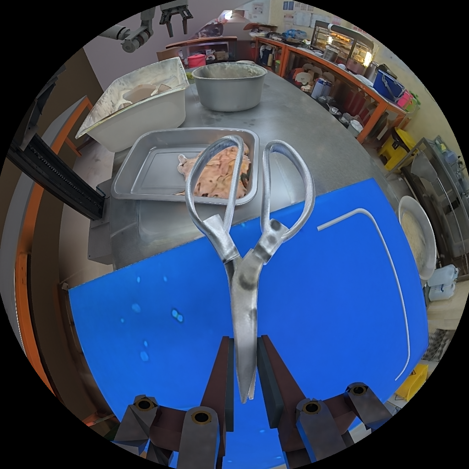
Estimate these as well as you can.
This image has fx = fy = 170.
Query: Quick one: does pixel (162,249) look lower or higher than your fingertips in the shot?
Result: Higher.
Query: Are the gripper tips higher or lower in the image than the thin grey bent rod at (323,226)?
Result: Lower.
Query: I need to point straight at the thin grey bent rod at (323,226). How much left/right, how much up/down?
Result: Right by 11.2 cm, up by 9.8 cm.
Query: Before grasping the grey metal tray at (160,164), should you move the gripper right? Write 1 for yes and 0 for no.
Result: 0
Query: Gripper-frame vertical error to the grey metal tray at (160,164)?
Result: Up by 27.4 cm.
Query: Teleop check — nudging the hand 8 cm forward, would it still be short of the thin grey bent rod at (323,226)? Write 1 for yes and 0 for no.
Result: 1
